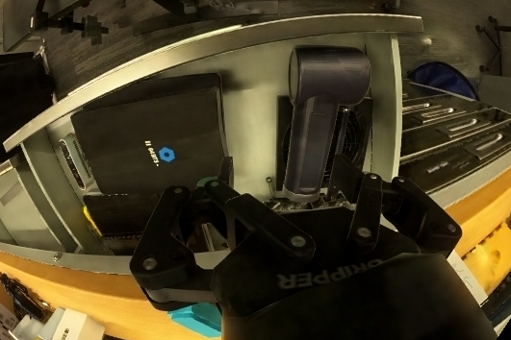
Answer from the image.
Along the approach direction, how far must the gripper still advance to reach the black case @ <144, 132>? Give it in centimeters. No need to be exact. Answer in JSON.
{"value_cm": 6}
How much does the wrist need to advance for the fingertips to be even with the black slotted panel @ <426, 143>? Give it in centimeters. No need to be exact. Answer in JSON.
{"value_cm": 13}
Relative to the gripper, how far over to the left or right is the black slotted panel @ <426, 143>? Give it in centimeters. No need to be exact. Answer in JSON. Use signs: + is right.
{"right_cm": 31}
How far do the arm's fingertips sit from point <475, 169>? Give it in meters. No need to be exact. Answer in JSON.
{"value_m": 0.35}
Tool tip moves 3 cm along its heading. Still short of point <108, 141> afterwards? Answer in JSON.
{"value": true}
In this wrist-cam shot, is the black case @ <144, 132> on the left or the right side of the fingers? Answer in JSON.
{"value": "left"}
